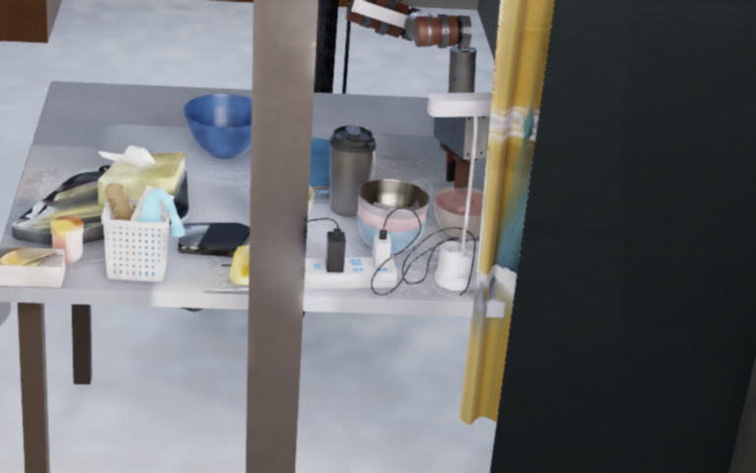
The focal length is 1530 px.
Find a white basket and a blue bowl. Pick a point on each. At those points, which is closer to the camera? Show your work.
White basket: pixel (119, 272), depth ≈ 261.7 cm
Blue bowl: pixel (214, 131), depth ≈ 298.7 cm
Comparison: 261.7 < 298.7
Closer to the camera: white basket
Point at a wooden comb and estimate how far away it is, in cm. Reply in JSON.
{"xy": [112, 191], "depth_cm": 260.1}
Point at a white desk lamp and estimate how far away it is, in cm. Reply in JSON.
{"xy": [478, 102], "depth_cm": 254.7}
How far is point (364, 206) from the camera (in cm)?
272.1
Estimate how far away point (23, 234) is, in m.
2.710
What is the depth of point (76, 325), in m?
3.548
